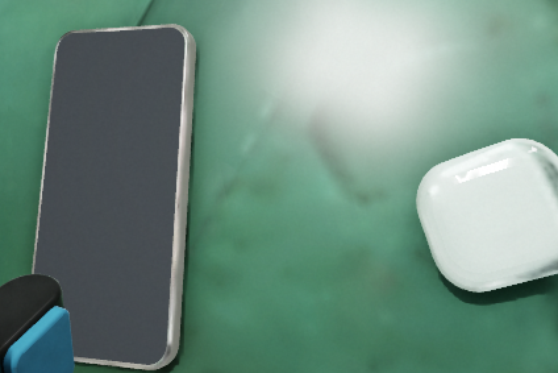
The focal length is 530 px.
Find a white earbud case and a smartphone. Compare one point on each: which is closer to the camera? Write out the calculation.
White earbud case: at (486, 214), depth ≈ 18.8 cm
Smartphone: at (109, 123), depth ≈ 25.3 cm
Compare the depths: 18.8 < 25.3
Closer to the camera: white earbud case
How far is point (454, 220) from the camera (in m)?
0.192
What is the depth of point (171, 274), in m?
0.231
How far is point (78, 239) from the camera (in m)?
0.247
